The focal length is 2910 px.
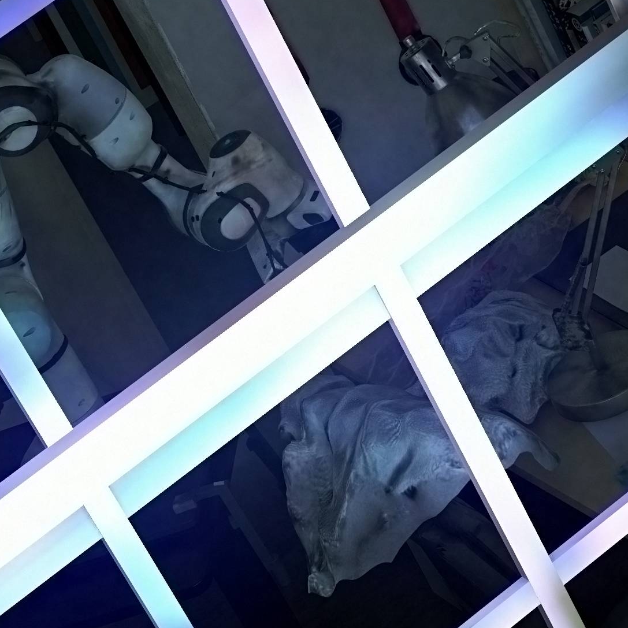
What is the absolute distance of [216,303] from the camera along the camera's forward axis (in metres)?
6.253

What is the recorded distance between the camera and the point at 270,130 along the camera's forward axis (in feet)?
15.399

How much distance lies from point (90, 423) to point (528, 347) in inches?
61.83

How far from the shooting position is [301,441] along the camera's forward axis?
13.575 ft

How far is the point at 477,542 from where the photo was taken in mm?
3889

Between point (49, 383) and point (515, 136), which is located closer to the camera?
point (515, 136)

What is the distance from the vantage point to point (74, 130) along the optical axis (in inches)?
164.85

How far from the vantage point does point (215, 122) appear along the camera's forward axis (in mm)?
4641

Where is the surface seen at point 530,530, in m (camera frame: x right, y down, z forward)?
(0.225, 0.225, 3.032)

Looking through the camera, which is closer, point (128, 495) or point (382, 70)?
point (128, 495)

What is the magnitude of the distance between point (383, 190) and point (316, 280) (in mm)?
2043

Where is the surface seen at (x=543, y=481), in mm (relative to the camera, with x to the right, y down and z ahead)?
(320, 233, 4056)

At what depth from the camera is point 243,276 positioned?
626.7 centimetres

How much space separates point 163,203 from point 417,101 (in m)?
0.568

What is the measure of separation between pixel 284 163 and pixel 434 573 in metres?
1.072

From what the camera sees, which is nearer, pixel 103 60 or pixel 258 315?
pixel 258 315

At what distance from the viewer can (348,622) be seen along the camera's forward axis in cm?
529.7
